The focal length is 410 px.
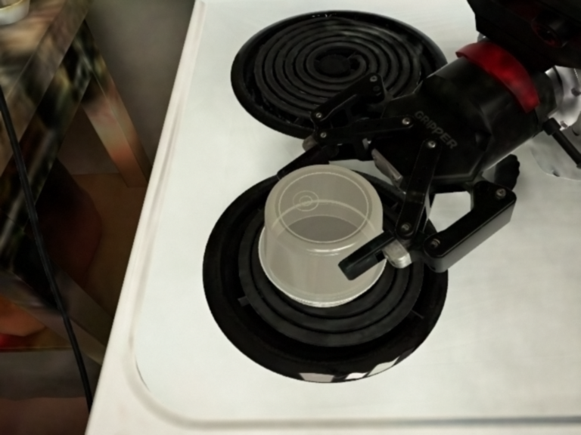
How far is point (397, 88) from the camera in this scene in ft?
1.428

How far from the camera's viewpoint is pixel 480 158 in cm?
25.0

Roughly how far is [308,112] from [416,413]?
289mm

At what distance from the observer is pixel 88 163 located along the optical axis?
1.034 metres

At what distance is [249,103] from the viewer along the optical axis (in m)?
0.443

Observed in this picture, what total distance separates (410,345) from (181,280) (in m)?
0.178

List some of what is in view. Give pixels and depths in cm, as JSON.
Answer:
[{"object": "translucent tub", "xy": [311, 231], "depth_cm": 25.7}, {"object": "burner", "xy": [313, 31], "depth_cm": 50.5}]

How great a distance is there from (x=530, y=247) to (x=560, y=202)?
6.0 cm

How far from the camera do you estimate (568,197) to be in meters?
0.356

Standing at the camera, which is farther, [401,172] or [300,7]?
[300,7]

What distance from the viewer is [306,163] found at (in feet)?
0.971

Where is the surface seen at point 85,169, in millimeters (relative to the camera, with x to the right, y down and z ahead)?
(-522, -122, 1052)

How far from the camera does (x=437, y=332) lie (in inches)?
11.54

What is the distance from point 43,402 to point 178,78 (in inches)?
41.44

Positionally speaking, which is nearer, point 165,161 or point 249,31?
point 165,161

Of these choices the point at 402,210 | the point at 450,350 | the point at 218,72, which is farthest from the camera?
the point at 218,72

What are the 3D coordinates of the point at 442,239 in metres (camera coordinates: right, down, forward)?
(0.086, 0.013, 0.232)

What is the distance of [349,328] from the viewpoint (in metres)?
0.288
